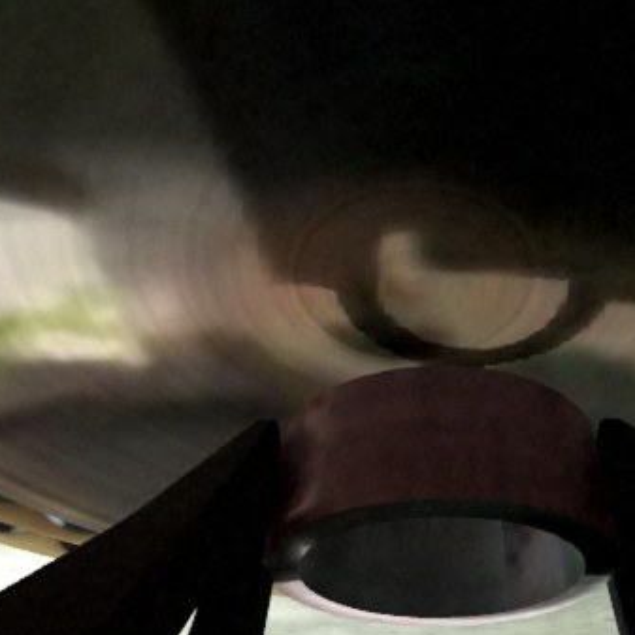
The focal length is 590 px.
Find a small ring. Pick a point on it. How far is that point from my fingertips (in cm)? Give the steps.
Where the fingertips would meet: at (438, 448), depth ≈ 9.6 cm
Small ring: at (462, 492), depth ≈ 6.8 cm
Ahead = object depth − fingertip depth = 6.8 − 9.6 = -2.8 cm
Right of the fingertips ≈ 0.1 cm
Down from the fingertips ≈ 0.0 cm
Straight-line distance = √(ahead² + right² + down²) = √((-2.8)² + 0.1² + 0.0²) = 2.8 cm
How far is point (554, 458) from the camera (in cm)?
7.6
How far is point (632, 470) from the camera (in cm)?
7.9
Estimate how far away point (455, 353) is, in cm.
13.9
